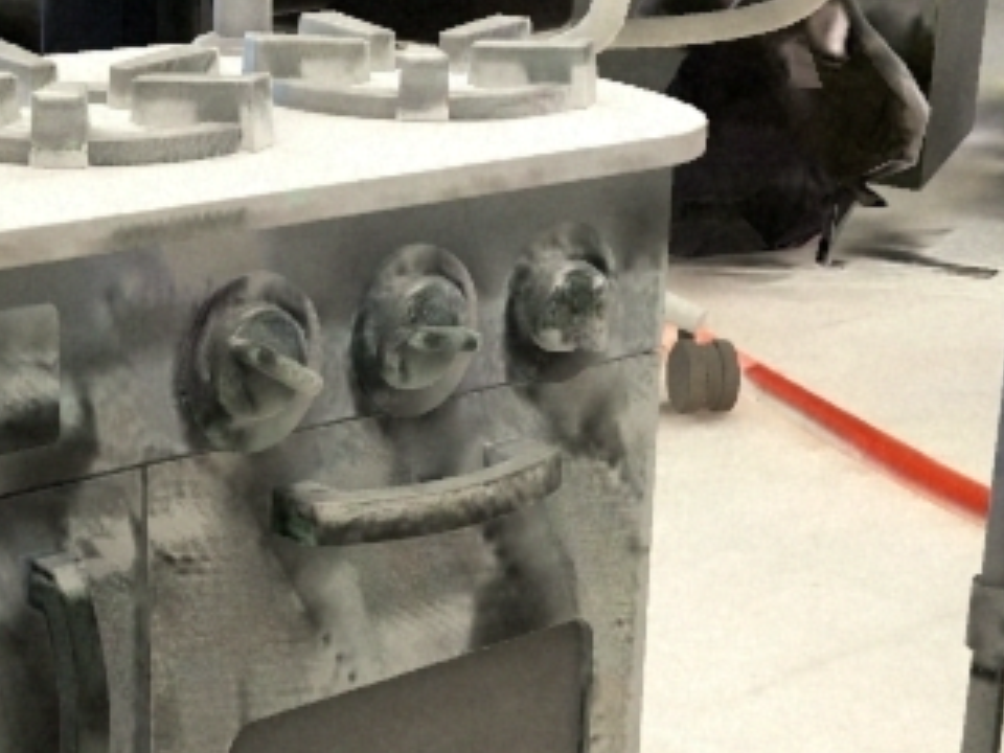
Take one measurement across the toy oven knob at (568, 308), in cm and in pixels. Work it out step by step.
Actual size ≈ 3.3 cm
Edges: (566, 351), (572, 261)
Size in pixels = sqrt((572 - 566)^2 + (351 - 261)^2) = 90 px
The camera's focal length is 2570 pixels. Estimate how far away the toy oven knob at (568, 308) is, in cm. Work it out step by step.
Depth = focal length * actual size / size in pixels = 2570 * 3.3 / 90 = 94.2 cm
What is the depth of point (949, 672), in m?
1.70
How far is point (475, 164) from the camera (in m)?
0.89
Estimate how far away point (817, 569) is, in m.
1.89
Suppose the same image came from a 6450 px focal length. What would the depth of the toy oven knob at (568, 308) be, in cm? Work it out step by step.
Depth = focal length * actual size / size in pixels = 6450 * 3.3 / 90 = 236.5 cm
